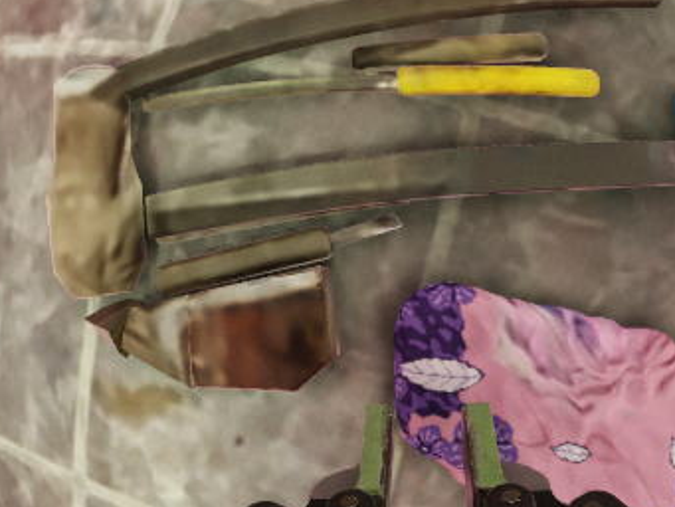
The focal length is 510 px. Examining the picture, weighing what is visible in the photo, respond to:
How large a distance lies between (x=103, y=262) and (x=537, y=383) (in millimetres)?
160

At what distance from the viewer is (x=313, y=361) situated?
0.171 m

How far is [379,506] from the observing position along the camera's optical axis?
0.363 ft

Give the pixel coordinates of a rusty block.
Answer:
(288,321)

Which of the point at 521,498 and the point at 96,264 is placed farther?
the point at 96,264

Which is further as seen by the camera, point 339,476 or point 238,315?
point 238,315

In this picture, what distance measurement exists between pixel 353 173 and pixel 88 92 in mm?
109

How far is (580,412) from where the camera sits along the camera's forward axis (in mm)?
160

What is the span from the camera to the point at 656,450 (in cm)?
15.4

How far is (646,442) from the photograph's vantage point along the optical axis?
0.510 ft

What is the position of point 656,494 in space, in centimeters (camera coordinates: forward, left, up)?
(15.4, -12.3, -9.2)

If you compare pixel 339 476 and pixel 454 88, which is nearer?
pixel 339 476

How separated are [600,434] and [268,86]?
0.178 meters

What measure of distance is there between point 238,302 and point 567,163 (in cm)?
12.6

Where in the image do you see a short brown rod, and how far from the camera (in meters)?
[418,50], 0.181 meters

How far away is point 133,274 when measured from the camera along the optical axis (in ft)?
0.607

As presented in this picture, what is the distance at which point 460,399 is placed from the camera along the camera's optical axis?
6.57 inches

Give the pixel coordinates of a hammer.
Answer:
(115, 262)

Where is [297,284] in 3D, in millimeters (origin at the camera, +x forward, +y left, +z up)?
(173, 13, -10)

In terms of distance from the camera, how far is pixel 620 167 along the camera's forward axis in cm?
16.4
